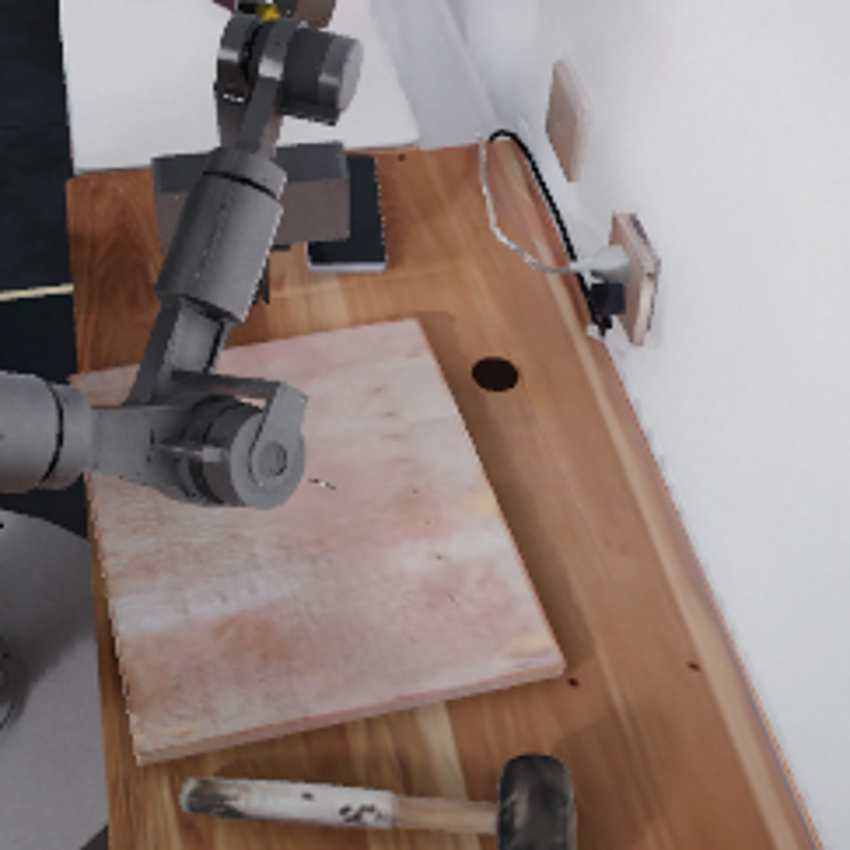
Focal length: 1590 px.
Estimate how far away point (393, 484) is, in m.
1.348
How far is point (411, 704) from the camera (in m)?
1.199
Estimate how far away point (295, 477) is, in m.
1.058
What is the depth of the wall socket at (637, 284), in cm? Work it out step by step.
Physical span ~ 11.4 cm
Edges: (631, 213), (643, 343)
Apparent span = sqrt((643 - 631)**2 + (343 - 213)**2) = 131 px
Depth = focal length * physical span / apparent span = 1590 * 11.4 / 131 = 138.4 cm
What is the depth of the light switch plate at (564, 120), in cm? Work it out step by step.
Physical span ~ 11.5 cm
Edges: (568, 62), (568, 181)
Apparent span = 181 - 62 = 119 px
Depth = focal length * physical span / apparent span = 1590 * 11.5 / 119 = 153.7 cm
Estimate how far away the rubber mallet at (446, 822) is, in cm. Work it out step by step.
Physical span ~ 22.5 cm
Edges: (249, 822), (572, 822)
Apparent span = 572 - 249 = 323 px
Depth = focal length * physical span / apparent span = 1590 * 22.5 / 323 = 110.8 cm
